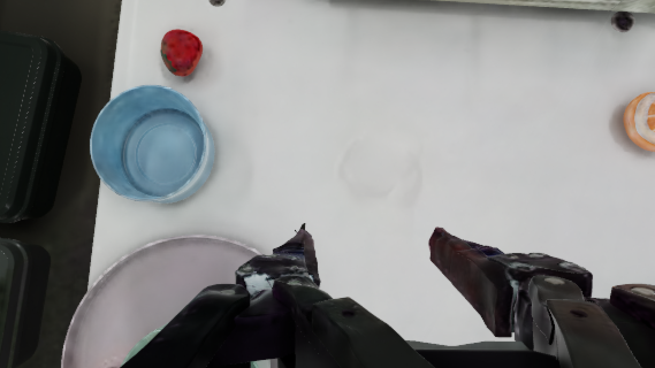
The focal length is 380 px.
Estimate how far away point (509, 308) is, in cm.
11.8
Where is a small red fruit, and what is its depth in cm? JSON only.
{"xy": [180, 60], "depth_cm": 39.2}
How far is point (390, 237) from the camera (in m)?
0.402
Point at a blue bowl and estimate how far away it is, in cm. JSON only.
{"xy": [152, 123], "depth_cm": 42.2}
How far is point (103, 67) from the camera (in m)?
1.048
